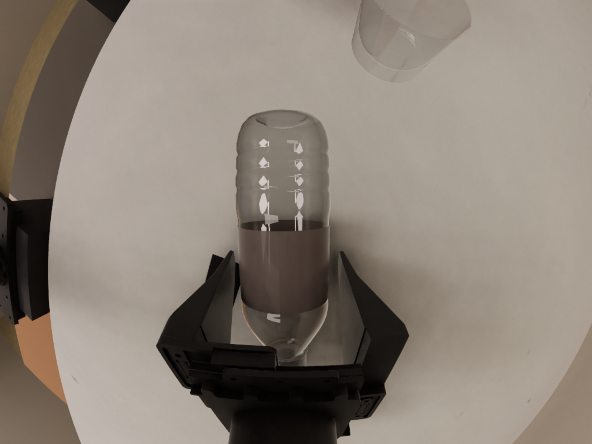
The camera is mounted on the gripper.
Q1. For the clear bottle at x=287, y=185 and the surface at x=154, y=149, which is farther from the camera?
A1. surface at x=154, y=149

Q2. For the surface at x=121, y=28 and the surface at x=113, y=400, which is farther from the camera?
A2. surface at x=113, y=400

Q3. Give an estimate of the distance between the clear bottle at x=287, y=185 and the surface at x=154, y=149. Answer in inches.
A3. 5.3

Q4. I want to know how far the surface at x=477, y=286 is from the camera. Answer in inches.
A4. 7.5

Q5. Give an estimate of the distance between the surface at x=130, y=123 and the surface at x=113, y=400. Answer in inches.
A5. 13.4

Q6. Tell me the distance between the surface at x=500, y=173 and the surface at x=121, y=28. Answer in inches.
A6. 16.0

